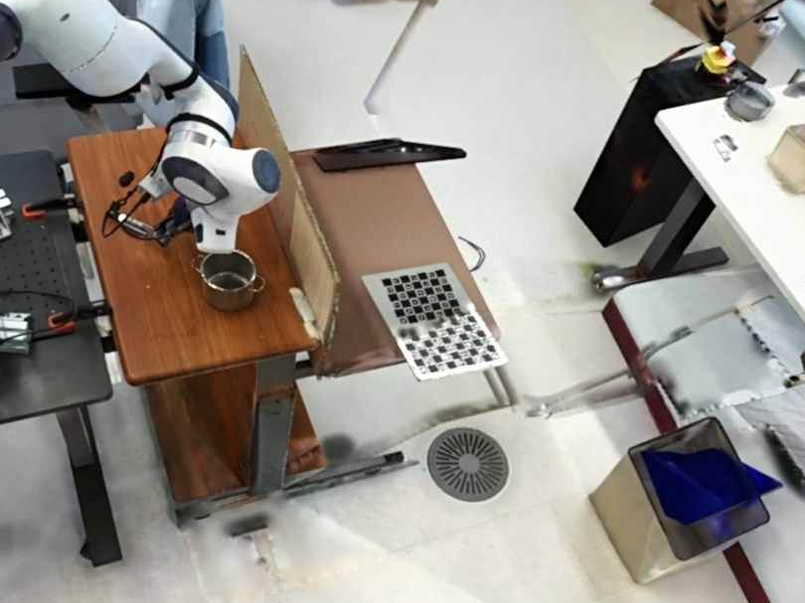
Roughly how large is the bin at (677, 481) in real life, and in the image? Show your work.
True size ≈ 39.4 cm
Edge pixels: (609, 535), (745, 462)
Apparent size = √((745 - 609)² + (535 - 462)²) = 154 px
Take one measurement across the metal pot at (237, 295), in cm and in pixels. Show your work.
True size ≈ 9.9 cm
Edge pixels: (203, 289), (255, 268)
Apparent size = √((255 - 203)² + (289 - 268)²) = 56 px
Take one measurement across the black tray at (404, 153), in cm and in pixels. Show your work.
True size ≈ 33.2 cm
Edge pixels: (313, 159), (448, 146)
Apparent size = √((448 - 313)² + (159 - 146)²) = 136 px
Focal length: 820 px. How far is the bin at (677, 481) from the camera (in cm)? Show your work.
Depth = focal length × true size / apparent size = 820 × 39.4 / 154 = 209.8 cm
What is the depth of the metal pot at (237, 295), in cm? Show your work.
Depth = focal length × true size / apparent size = 820 × 9.9 / 56 = 145.0 cm
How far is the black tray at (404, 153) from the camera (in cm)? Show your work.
Depth = focal length × true size / apparent size = 820 × 33.2 / 136 = 200.2 cm
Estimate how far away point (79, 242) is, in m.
1.650
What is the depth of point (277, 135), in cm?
151.3
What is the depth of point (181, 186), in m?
1.288
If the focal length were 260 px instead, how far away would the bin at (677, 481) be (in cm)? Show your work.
Depth = focal length × true size / apparent size = 260 × 39.4 / 154 = 66.5 cm
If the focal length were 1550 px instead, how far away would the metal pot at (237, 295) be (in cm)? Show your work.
Depth = focal length × true size / apparent size = 1550 × 9.9 / 56 = 274.0 cm
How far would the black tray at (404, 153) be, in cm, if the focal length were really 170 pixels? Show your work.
Depth = focal length × true size / apparent size = 170 × 33.2 / 136 = 41.5 cm
